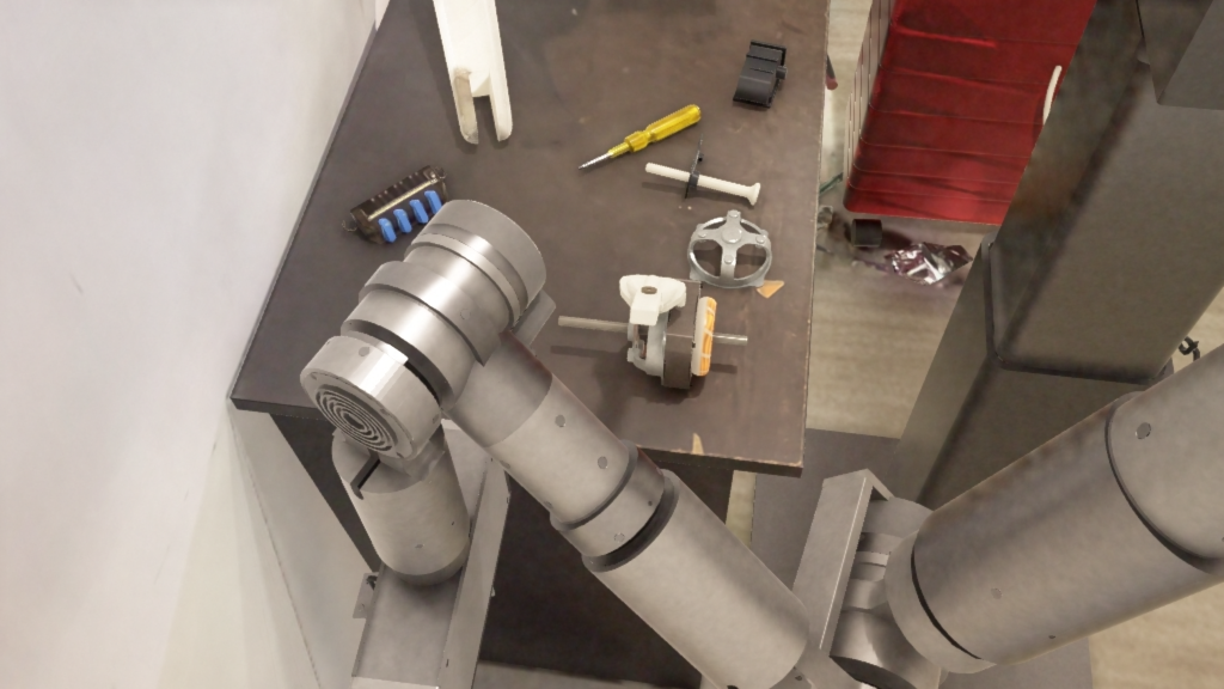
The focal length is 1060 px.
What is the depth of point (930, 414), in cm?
117.1
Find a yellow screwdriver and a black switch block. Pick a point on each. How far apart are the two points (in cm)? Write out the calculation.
Yellow screwdriver: pixel (677, 117), depth ≈ 101.0 cm
Black switch block: pixel (378, 226), depth ≈ 94.2 cm
Gap in the image plane ≈ 29.1 cm
Depth gap = 101.0 - 94.2 = 6.8 cm
Distance = √(gap in the image plane² + depth gap²) = √(29.1² + 6.8²) = 29.9 cm
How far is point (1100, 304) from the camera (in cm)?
85.9
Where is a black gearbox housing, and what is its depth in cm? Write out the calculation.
Location: (748, 90)
Edges: (754, 105), (772, 43)
Apparent size = √((772 - 754)² + (105 - 43)²) = 65 px
Actual size ≈ 6.4 cm
Distance from the camera = focal length × actual size / apparent size = 1060 × 6.4 / 65 = 104.4 cm
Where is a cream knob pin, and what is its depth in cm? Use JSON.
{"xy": [747, 193], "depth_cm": 95.7}
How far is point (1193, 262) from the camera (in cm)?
80.2
